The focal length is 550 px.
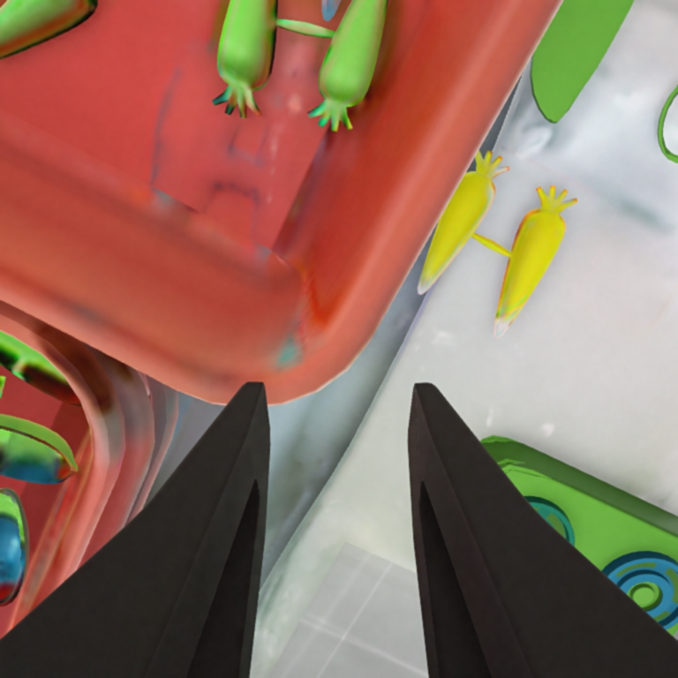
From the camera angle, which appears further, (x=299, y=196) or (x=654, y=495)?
(x=654, y=495)

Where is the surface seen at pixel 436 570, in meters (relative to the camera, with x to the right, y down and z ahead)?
(0.014, 0.032, 0.077)

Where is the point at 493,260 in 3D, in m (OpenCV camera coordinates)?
(0.048, -0.024, 0.172)

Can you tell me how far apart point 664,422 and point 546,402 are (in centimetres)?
4.0

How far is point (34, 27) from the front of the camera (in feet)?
0.437

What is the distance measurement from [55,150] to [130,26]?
3.7 centimetres

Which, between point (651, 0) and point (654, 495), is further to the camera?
point (654, 495)

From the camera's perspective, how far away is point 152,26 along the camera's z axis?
13.6 cm

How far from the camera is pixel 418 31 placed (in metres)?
0.132

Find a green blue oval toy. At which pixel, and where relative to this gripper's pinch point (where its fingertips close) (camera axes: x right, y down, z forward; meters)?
(29, 454), offset (-0.087, 0.021, 0.063)

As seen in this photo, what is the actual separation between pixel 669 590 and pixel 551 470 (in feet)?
0.180

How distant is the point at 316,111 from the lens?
0.134 m

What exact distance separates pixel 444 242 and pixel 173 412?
0.092m

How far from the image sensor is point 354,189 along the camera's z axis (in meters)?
0.134

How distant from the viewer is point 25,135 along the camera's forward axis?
0.475 feet

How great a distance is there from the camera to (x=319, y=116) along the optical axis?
14.0 cm

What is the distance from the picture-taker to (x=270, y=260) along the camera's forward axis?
0.151 meters

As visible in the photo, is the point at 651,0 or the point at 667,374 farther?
the point at 667,374
